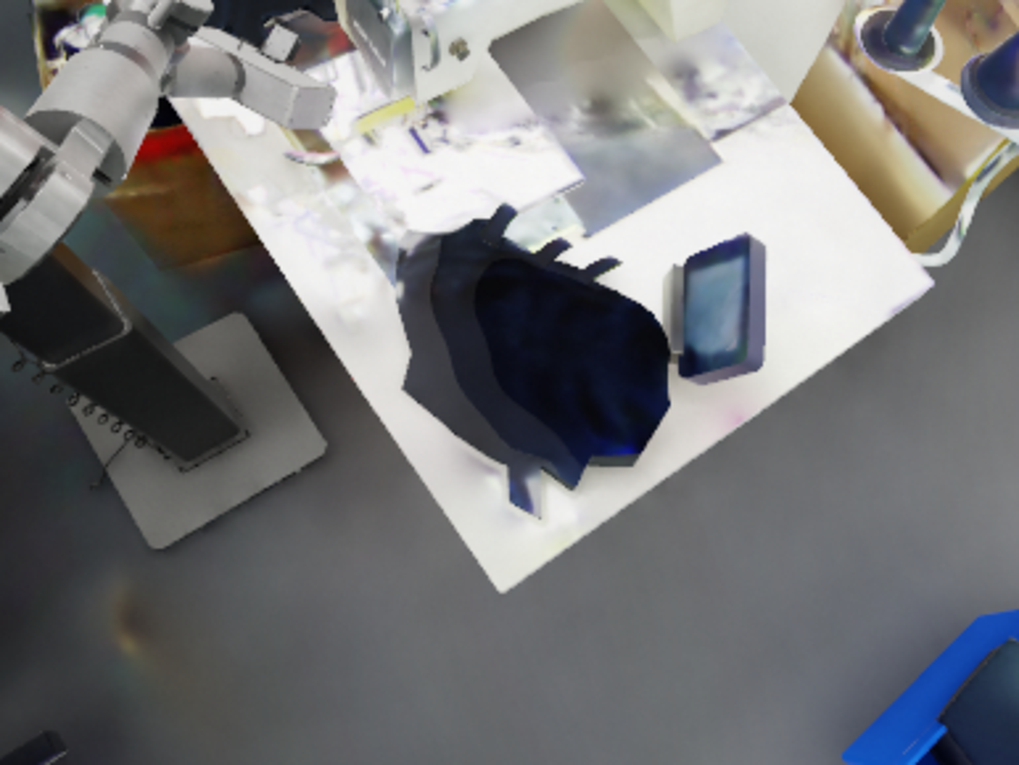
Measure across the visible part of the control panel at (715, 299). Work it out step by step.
Actual size: about 22.1 cm
Edge pixels: (715, 245), (715, 381)
Size in the image = 381 - 245 = 136 px
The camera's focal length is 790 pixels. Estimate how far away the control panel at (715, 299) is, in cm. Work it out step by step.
Depth = focal length * actual size / size in the image = 790 * 22.1 / 136 = 128.4 cm
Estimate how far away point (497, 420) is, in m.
1.178
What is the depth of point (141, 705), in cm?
188.0
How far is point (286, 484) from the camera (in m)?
2.090
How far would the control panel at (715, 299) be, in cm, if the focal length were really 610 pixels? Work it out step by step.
Depth = focal length * actual size / size in the image = 610 * 22.1 / 136 = 99.1 cm
